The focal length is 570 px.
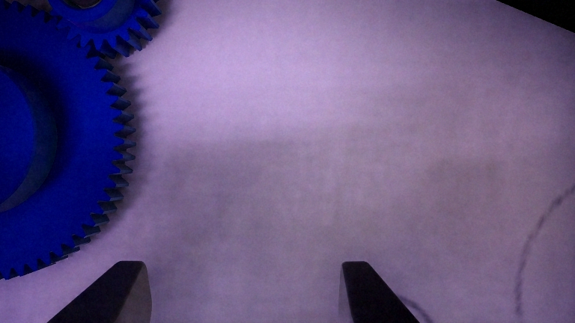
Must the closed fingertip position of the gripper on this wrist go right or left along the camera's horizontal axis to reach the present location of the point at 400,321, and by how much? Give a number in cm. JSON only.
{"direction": "right", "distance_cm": 2.1}

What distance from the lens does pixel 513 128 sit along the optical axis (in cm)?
13.2

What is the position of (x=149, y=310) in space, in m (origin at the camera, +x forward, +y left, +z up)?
(0.091, 0.022, -0.024)

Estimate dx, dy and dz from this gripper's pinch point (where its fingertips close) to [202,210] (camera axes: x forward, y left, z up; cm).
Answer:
(4.1, 1.3, 0.9)

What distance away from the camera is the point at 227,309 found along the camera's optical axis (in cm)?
13.2

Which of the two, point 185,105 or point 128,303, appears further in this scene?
point 185,105

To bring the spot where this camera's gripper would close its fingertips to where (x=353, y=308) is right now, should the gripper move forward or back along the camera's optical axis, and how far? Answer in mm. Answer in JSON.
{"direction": "back", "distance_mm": 17}

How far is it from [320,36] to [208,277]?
0.062 meters

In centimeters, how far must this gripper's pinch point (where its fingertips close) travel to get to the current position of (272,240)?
4.1

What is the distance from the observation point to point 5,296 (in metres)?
0.133

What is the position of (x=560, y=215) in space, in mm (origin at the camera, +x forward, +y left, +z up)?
(132, -63, -13)

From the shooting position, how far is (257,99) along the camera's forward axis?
13.3 centimetres

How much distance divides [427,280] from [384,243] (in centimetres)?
1.3

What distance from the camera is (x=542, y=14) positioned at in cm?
13.9

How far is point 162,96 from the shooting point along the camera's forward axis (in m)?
0.134

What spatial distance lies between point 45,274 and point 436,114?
0.326 ft

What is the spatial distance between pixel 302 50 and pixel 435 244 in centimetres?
5.5

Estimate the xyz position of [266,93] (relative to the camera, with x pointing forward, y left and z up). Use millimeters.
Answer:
(133, 5, 16)

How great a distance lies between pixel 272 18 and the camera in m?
0.134

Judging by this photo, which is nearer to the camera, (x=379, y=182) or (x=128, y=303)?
(x=128, y=303)

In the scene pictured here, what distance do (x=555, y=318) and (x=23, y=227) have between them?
0.400 feet

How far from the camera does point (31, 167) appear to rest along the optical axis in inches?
4.50

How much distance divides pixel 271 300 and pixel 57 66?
0.234ft

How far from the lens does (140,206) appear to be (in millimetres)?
133
